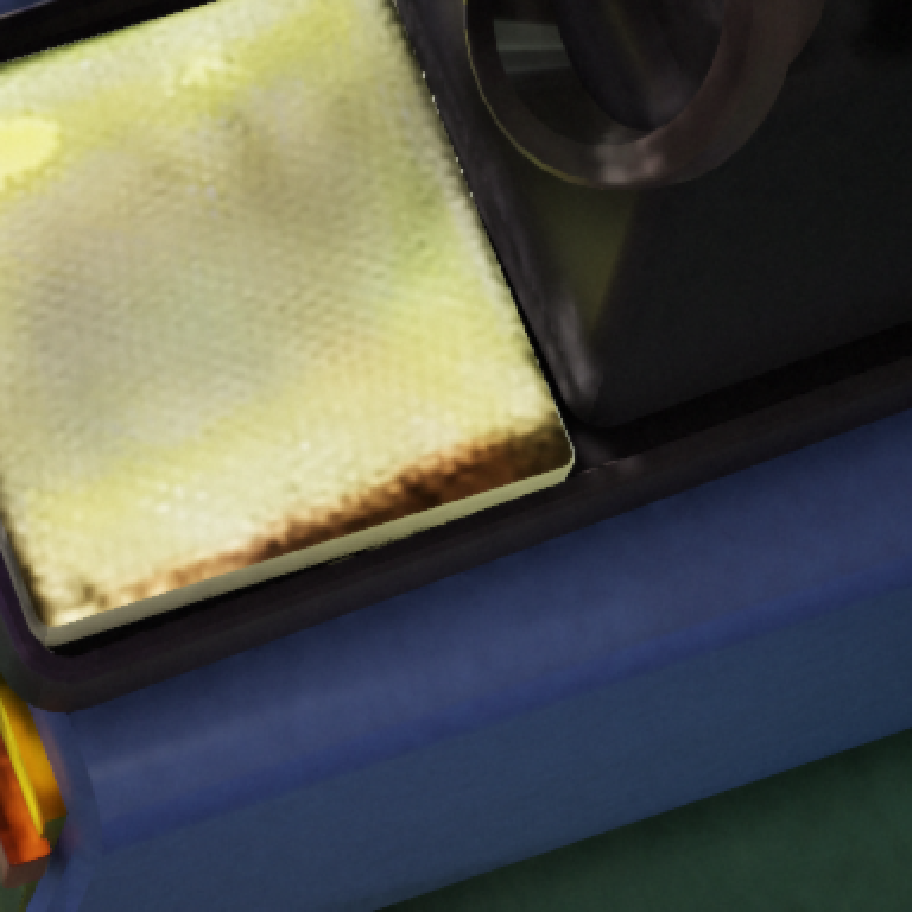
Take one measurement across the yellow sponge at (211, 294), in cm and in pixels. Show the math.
Physical size ~ 7.3 cm
Opposite edges: (116, 30), (309, 564)
Size in pixels = sqrt((309 - 116)**2 + (564 - 30)**2) = 568 px
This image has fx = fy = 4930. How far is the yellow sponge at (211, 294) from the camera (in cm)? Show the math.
Distance from the camera = focal length * physical size / size in pixels = 4930 * 7.3 / 568 = 63.4 cm
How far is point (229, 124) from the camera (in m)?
0.614
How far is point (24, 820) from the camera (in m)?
0.616
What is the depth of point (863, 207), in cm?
59.9
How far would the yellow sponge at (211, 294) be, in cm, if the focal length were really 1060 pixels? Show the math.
Distance from the camera = focal length * physical size / size in pixels = 1060 * 7.3 / 568 = 13.6 cm
